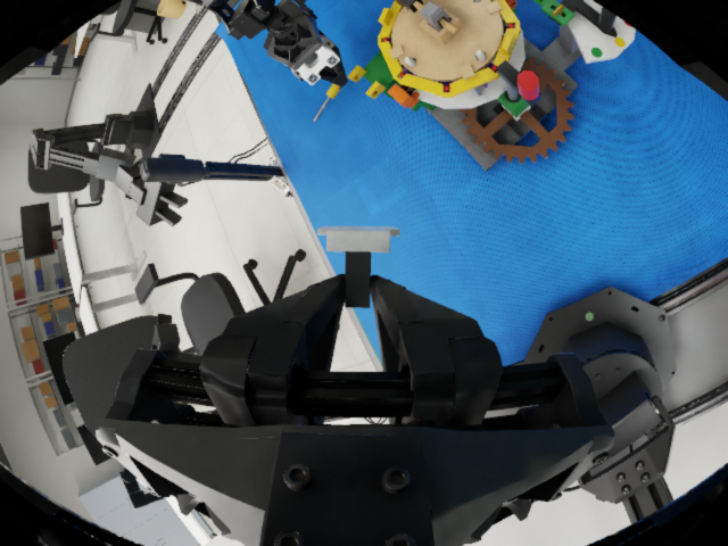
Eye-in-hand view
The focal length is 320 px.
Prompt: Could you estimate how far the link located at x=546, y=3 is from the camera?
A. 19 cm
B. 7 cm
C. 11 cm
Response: A.

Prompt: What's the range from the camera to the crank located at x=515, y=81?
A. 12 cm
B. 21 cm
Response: B.

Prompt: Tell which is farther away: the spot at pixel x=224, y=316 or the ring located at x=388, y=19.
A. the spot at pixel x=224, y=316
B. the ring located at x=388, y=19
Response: A.

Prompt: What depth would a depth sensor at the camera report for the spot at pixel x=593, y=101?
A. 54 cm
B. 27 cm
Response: B.

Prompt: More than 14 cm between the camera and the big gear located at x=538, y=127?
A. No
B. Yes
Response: B.

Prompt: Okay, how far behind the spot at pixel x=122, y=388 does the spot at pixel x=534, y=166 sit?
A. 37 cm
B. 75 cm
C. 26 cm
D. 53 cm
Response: C.

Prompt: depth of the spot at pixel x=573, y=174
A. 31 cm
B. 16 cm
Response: A.

